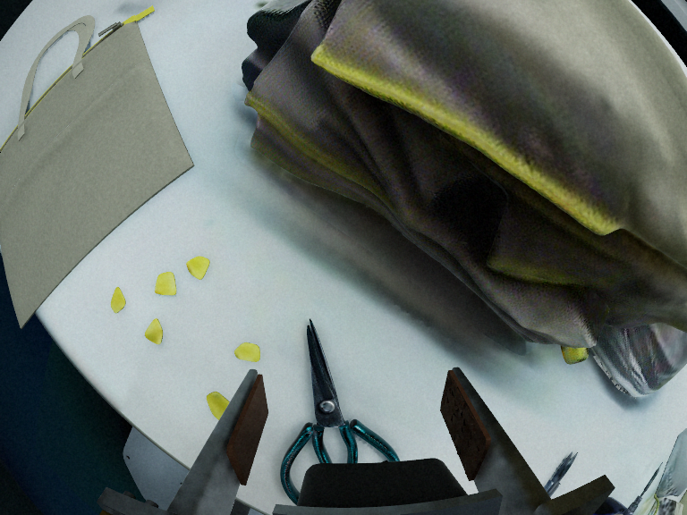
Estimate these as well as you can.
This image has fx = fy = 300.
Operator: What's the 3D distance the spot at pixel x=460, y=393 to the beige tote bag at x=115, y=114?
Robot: They're about 34.5 centimetres apart.
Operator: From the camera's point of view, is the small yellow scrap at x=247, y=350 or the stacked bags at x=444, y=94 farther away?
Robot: The small yellow scrap is more distant.
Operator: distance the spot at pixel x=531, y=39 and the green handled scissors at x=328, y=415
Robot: Around 23.5 centimetres, point to point.
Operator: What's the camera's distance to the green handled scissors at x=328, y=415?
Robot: Roughly 19.6 centimetres.
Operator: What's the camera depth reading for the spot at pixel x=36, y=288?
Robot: Roughly 19.3 centimetres.
